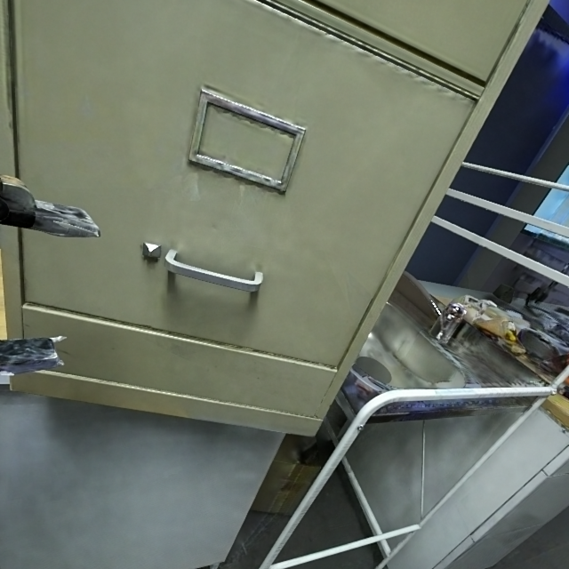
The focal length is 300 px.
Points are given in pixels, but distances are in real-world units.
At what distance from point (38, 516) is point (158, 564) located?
406mm

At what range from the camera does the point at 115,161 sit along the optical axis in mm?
256

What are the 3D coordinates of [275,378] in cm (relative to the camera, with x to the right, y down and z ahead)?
(-1.2, 11.6, 37.6)

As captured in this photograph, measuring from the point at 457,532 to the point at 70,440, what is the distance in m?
1.11

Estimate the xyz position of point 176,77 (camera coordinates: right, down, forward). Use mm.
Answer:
(-83, -159, 233)

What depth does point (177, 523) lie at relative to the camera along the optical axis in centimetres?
72.3

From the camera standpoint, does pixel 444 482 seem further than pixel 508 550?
No

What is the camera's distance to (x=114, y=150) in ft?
0.83

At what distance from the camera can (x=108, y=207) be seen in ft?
0.90

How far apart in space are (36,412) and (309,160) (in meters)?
0.53

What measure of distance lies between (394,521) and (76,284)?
138.1 cm

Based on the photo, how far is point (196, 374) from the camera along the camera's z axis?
0.36 meters

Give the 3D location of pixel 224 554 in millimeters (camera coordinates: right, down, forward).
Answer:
(-175, 787, 886)

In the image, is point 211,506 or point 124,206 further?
point 211,506

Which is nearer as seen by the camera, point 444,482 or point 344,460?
point 444,482

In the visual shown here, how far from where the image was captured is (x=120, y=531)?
26.30 inches

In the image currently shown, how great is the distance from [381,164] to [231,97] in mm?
140

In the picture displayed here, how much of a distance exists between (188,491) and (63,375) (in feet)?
1.56

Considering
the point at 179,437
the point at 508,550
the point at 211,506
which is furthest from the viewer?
the point at 508,550

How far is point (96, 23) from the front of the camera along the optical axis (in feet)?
0.71

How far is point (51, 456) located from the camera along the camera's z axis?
1.644ft

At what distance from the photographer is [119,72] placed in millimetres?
229

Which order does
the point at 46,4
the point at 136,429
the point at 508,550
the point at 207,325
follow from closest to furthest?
the point at 46,4 < the point at 207,325 < the point at 136,429 < the point at 508,550
